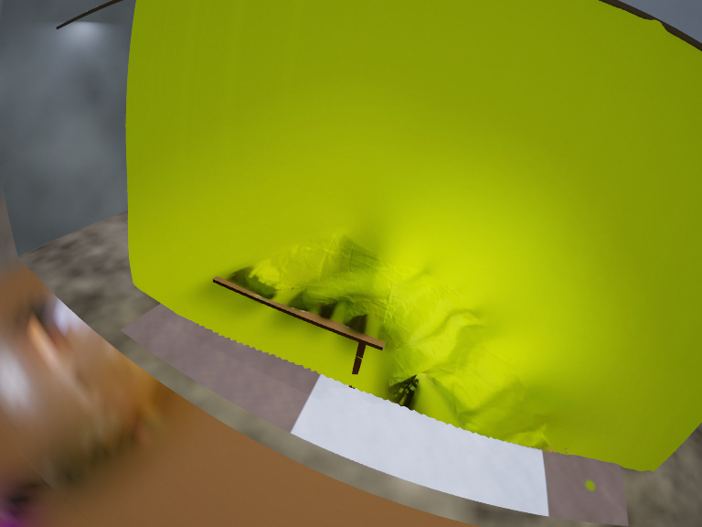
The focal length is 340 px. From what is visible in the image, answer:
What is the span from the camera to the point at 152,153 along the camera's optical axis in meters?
1.377

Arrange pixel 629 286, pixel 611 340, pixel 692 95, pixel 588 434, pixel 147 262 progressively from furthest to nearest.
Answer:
pixel 147 262, pixel 588 434, pixel 611 340, pixel 629 286, pixel 692 95

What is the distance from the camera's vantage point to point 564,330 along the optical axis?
0.994 meters

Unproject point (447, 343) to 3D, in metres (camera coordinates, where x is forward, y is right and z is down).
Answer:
(1.191, 0.349, 0.289)

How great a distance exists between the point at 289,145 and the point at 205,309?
2.943 ft

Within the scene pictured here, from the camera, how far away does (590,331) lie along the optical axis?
0.952m

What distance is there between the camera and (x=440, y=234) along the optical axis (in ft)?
3.529

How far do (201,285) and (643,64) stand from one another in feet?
6.163

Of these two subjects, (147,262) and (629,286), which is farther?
(147,262)

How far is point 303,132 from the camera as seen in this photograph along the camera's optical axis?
1.093 meters

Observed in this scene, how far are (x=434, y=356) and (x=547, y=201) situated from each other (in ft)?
2.219

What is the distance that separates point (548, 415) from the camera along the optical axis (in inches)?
44.13

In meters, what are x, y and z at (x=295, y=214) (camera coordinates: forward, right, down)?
(1.290, -0.210, -0.186)

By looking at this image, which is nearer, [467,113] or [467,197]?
[467,113]

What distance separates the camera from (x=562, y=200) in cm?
85.5

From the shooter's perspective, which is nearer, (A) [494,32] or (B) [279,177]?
(A) [494,32]

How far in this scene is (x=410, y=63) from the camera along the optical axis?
86.4 cm

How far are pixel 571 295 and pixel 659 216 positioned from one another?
1.258ft

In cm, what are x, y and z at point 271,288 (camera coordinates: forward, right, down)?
(137.3, -32.5, 10.2)

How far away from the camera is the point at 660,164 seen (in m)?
0.674

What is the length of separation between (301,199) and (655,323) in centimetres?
135.7

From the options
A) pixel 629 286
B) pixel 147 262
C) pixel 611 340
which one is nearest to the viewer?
pixel 629 286

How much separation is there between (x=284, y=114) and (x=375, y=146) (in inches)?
13.01
